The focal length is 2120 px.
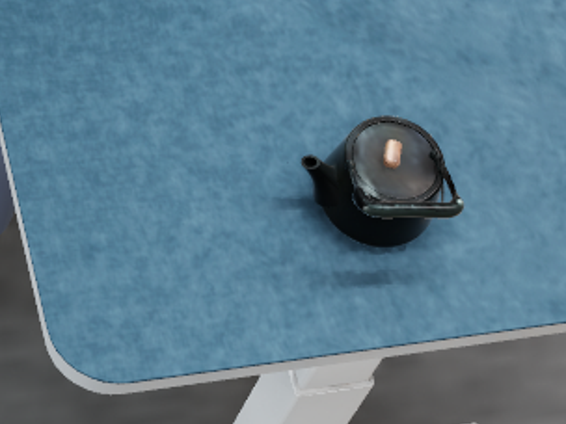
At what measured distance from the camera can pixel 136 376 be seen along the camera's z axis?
1500 millimetres

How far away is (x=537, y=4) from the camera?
175.7 centimetres

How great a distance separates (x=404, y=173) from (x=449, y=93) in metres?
0.141

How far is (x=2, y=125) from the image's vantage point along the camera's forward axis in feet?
5.160

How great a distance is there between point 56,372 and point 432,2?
0.755 m

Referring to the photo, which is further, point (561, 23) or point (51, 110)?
point (561, 23)

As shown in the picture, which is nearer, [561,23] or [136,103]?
[136,103]

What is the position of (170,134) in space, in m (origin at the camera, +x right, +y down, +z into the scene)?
(-0.085, -0.058, 1.605)

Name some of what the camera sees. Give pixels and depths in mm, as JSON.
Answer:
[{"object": "black kettle", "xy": [367, 212], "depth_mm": 1520}]

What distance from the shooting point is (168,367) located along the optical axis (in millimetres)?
1510

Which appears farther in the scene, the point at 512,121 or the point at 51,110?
the point at 512,121

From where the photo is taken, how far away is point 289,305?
155.9 cm

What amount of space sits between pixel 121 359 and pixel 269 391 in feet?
1.766

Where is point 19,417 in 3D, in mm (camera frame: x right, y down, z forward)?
(-279, 218, 2258)

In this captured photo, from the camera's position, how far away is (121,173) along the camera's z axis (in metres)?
1.578

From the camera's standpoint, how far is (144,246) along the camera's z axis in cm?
155.3

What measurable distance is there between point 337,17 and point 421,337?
0.284 metres

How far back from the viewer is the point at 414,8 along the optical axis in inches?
67.81
